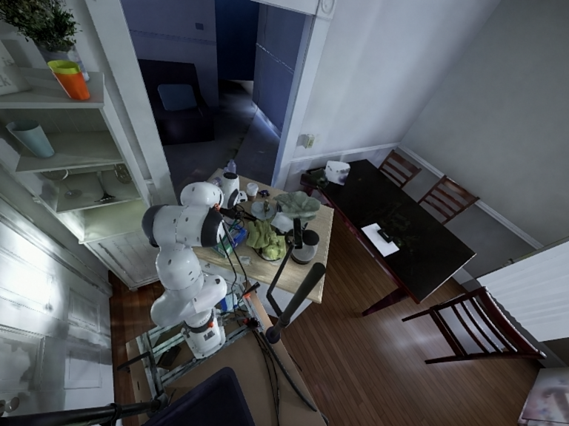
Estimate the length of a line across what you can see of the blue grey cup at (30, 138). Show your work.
True size ≈ 9.7 cm
Edge pixels: (24, 145), (41, 127)
Size in pixels = √((41 − 24)² + (145 − 127)²) = 25 px
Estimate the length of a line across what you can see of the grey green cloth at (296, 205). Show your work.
True size ≈ 29.6 cm
Edge pixels: (278, 194), (316, 217)
Size in pixels = √((316 − 278)² + (217 − 194)²) = 44 px
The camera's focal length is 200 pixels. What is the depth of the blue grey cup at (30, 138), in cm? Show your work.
Distance = focal length × true size / size in pixels = 200 × 9.7 / 25 = 77.6 cm
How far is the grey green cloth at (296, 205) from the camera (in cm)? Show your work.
Distance = focal length × true size / size in pixels = 200 × 29.6 / 44 = 134.5 cm
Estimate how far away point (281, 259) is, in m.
1.249
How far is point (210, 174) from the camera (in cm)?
289.0
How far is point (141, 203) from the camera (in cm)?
138.0
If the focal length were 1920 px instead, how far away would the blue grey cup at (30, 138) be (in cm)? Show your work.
Distance = focal length × true size / size in pixels = 1920 × 9.7 / 25 = 745.0 cm
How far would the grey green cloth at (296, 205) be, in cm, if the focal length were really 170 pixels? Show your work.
Distance = focal length × true size / size in pixels = 170 × 29.6 / 44 = 114.4 cm
